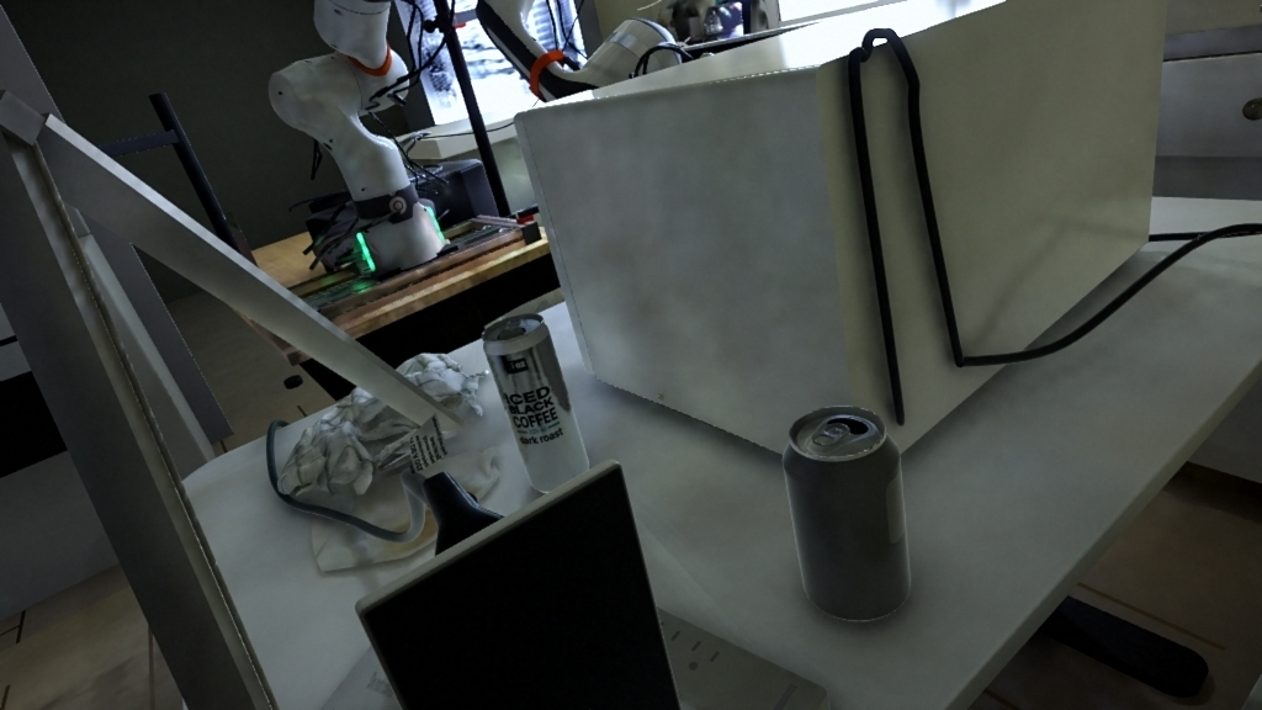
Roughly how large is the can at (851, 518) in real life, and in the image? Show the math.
Actual size: about 12.8 cm
Endpoints: (832, 406), (868, 620)
Size in the image = sqrt((868 - 832)^2 + (620 - 406)^2) = 217 px
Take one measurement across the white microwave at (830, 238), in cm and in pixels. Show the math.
Actual size: about 61.7 cm
Endpoints: (569, 314), (1155, 145)
Size in the image = sqrt((1155 - 569)^2 + (314 - 145)^2) = 610 px
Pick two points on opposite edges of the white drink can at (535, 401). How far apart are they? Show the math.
Actual size: about 5.6 cm
Endpoints: (505, 412), (567, 391)
Size in the image = sqrt((567 - 505)^2 + (412 - 391)^2) = 65 px
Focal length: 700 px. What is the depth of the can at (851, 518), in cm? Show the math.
Depth = focal length * actual size / size in the image = 700 * 12.8 / 217 = 41.3 cm
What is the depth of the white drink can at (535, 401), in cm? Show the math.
Depth = focal length * actual size / size in the image = 700 * 5.6 / 65 = 60.3 cm
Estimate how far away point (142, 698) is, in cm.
161.1
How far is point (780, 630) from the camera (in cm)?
43.6
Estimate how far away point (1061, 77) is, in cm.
57.5
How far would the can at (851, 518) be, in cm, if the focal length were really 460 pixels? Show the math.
Depth = focal length * actual size / size in the image = 460 * 12.8 / 217 = 27.1 cm
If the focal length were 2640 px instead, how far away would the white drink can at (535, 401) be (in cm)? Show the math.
Depth = focal length * actual size / size in the image = 2640 * 5.6 / 65 = 227.4 cm
